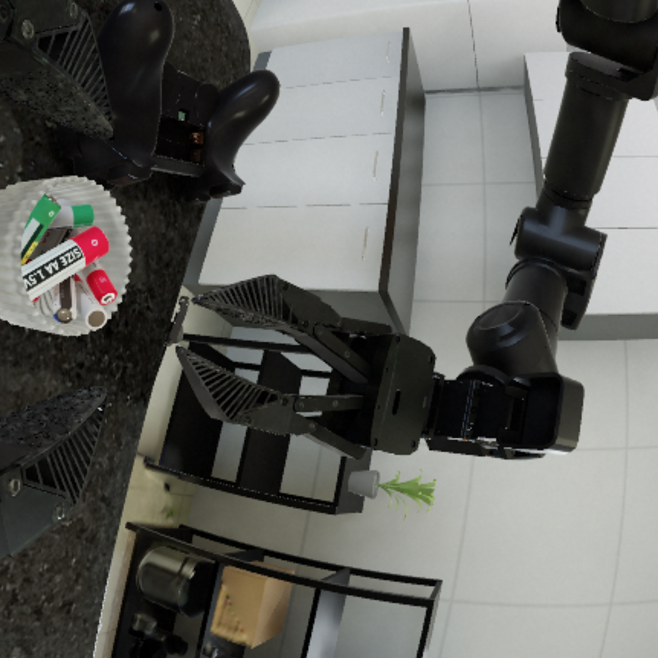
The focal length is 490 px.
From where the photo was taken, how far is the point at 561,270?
569 mm

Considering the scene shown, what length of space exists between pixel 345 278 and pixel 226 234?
59.2cm

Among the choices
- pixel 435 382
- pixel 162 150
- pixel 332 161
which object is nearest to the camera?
pixel 162 150

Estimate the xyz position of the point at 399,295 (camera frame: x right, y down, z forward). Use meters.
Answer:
(0.278, -0.130, 1.935)

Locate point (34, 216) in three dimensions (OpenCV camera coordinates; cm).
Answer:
(-11.9, -4.1, 16.9)

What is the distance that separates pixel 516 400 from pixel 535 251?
35.1 cm

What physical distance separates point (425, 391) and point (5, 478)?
27.6 centimetres

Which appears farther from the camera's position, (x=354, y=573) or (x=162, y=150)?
(x=354, y=573)

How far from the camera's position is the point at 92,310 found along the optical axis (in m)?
0.187

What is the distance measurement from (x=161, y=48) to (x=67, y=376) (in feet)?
0.559

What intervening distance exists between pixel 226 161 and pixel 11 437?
0.227 meters

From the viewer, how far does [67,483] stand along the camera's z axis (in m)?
0.132

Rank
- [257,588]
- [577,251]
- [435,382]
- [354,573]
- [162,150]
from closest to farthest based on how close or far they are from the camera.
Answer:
[162,150] < [435,382] < [577,251] < [257,588] < [354,573]

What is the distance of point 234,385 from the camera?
0.271m

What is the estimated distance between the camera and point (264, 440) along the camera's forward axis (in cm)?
195.9

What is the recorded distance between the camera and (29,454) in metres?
0.114

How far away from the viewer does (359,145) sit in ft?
6.568

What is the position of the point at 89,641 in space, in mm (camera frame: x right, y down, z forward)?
(-141, 205, 243)

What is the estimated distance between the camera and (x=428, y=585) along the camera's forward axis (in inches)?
69.60

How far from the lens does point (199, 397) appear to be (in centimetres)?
27.3

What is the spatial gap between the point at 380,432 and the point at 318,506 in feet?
4.780

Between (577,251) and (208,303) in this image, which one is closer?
(208,303)

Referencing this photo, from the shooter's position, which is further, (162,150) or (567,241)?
(567,241)
